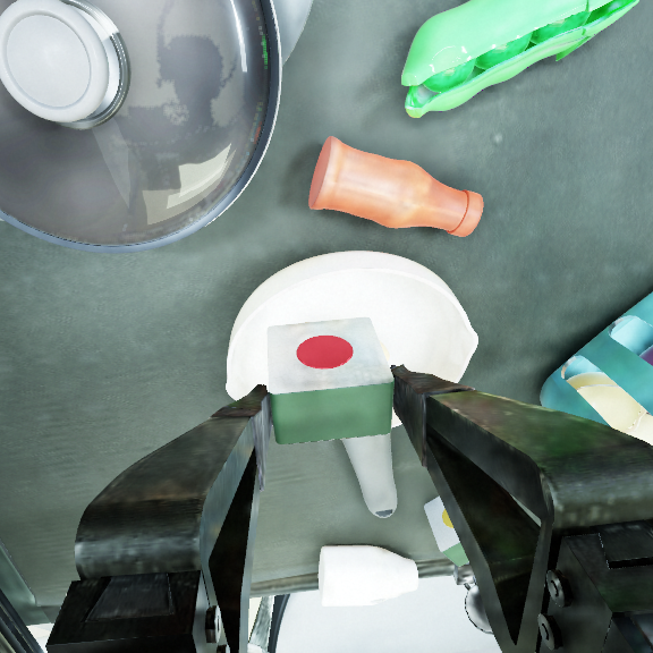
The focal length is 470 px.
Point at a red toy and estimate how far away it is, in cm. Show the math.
Position in the image: (338, 168)
Edge pixels: (315, 170), (478, 222)
Size in pixels = sqrt((478 - 315)^2 + (222 - 170)^2) = 171 px
Actual size: about 7.6 cm
Distance = focal length * actual size / size in pixels = 470 * 7.6 / 171 = 20.9 cm
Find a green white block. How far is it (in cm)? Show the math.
Position in the image: (354, 387)
Edge pixels: (268, 386), (392, 374)
Size in pixels = sqrt((392 - 268)^2 + (386 - 374)^2) = 125 px
Actual size: about 3.7 cm
Distance = focal length * actual size / size in pixels = 470 * 3.7 / 125 = 13.9 cm
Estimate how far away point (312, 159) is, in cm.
21.6
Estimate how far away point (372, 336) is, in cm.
15.5
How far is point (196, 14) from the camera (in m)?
0.128
